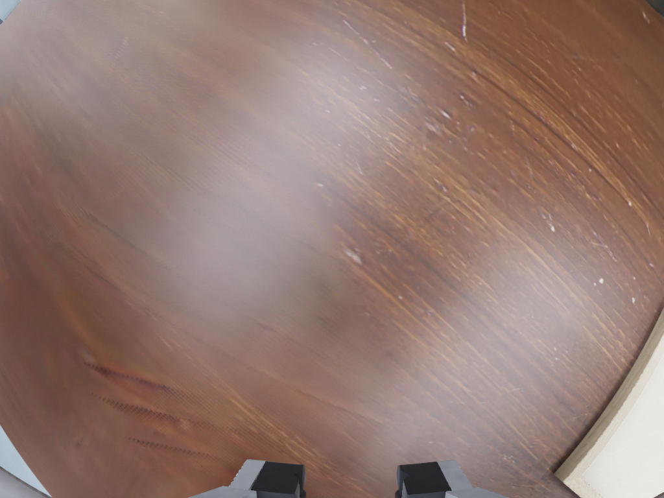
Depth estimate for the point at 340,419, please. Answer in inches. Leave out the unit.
6
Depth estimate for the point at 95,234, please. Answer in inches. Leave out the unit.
7
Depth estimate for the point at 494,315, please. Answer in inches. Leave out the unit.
6
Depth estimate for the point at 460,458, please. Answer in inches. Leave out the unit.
6
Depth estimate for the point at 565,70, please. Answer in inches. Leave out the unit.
7
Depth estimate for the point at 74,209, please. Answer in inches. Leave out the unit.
7
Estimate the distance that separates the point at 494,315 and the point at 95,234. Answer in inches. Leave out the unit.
9
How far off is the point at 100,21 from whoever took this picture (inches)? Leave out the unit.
8
